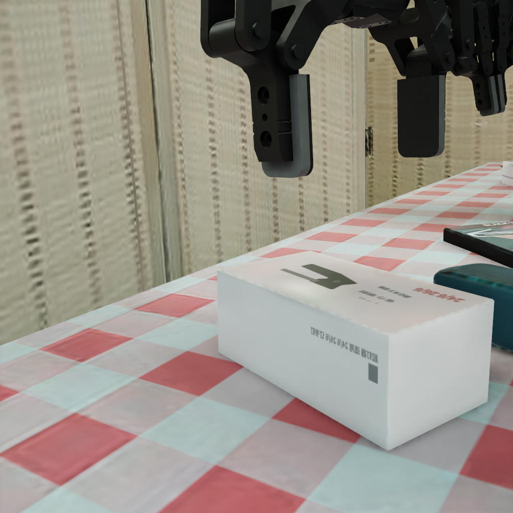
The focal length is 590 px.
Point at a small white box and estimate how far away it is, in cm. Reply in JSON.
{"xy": [332, 311], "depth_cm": 24.4}
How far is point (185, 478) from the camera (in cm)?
21.7
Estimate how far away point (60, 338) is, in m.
0.36
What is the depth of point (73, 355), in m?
0.33
